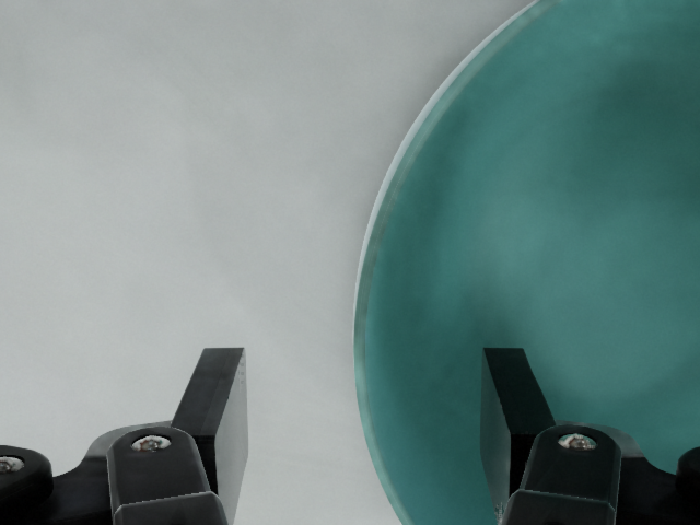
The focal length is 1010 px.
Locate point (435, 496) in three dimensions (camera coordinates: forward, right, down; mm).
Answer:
(251, 21, 58)

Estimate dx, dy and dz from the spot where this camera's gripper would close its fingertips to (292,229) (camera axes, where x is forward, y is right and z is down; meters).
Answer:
(0.087, -0.018, -0.033)

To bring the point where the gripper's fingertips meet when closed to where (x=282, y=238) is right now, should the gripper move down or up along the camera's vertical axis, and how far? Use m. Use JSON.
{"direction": "up", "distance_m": 0.031}

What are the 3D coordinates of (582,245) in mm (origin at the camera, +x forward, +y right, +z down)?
(282, 65, -5)

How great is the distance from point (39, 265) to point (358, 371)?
0.332ft

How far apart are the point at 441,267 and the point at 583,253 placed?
1.63 inches

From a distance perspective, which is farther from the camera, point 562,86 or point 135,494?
point 562,86

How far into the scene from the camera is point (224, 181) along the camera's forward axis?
266 millimetres

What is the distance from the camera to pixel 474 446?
0.913 ft

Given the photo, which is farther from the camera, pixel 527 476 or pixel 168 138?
pixel 168 138

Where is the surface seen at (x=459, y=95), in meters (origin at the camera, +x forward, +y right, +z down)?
(0.243, 0.027, -0.040)

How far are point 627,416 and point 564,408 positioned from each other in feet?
0.06

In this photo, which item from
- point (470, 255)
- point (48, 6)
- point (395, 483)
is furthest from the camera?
point (470, 255)

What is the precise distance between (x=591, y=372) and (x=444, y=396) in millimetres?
47

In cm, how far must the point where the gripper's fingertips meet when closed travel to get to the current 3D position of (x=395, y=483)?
4.6

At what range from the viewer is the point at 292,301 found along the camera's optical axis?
27.7cm

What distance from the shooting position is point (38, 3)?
0.25 m

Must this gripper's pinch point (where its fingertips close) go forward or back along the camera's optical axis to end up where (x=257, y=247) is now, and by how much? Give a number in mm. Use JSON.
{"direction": "forward", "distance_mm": 87}

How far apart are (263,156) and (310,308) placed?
0.145 feet

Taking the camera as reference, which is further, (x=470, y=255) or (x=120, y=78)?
(x=470, y=255)

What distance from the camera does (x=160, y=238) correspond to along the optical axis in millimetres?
268

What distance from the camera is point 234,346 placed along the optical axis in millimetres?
278

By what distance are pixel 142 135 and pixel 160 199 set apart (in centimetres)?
1.7

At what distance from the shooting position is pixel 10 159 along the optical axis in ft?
0.84

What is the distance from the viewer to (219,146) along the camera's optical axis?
26.3 cm

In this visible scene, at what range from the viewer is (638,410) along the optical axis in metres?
0.30

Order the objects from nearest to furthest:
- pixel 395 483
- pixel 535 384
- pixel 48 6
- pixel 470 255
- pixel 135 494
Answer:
pixel 135 494, pixel 535 384, pixel 395 483, pixel 48 6, pixel 470 255
